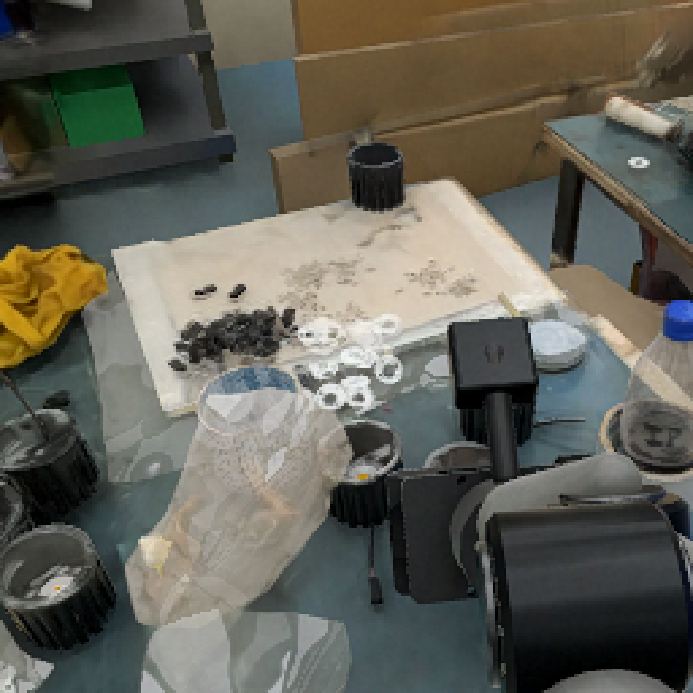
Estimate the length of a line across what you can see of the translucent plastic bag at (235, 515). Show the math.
Physical size ~ 9.0 cm
Edge pixels: (176, 486), (302, 548)
Apparent size = sqrt((302 - 176)**2 + (548 - 486)**2) = 140 px
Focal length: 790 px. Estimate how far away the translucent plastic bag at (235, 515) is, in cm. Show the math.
Distance = focal length * physical size / apparent size = 790 * 9.0 / 140 = 50.8 cm
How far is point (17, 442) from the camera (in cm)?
58.3
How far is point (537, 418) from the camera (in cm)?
66.3
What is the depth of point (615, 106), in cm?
107.1
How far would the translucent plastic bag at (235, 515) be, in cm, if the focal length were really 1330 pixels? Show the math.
Distance = focal length * physical size / apparent size = 1330 * 9.0 / 140 = 85.5 cm
